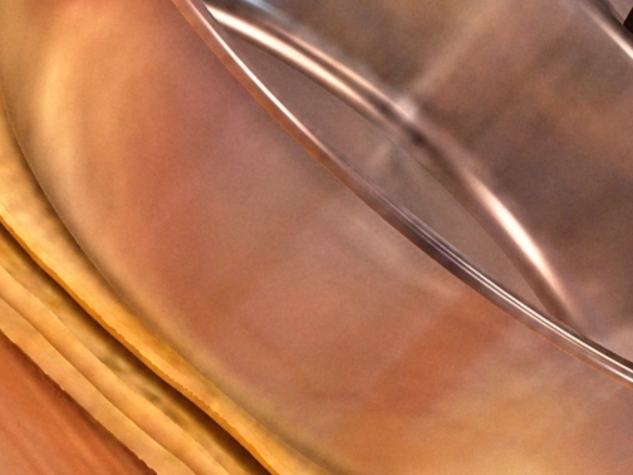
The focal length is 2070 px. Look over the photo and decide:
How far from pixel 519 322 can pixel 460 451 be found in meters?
0.018

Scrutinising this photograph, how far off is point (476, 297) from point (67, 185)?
0.128 ft

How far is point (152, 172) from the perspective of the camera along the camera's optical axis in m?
0.179

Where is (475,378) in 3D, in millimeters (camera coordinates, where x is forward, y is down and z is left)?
(176, 12, -13)

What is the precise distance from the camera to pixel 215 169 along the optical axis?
0.175 m

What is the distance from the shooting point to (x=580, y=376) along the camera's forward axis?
17.6 centimetres

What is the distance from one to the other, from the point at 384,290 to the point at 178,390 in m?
0.022

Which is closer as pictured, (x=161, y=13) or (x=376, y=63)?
(x=161, y=13)

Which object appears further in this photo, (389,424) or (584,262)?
(584,262)

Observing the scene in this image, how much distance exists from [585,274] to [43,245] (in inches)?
3.48

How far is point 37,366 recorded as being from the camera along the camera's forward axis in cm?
17.9

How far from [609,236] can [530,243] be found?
0.034 feet

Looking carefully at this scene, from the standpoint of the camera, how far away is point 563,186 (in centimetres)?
25.4

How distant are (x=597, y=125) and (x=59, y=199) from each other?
8.9 cm

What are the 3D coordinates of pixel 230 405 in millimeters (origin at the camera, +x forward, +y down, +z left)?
(181, 15, 8)

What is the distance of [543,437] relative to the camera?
0.593 ft

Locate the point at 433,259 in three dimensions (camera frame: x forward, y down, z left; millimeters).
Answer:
(167, 2, -9)

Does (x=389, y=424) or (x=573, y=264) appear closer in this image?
(x=389, y=424)

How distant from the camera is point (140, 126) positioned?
17.9cm

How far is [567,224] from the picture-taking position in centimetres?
25.4

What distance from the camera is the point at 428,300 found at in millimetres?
172
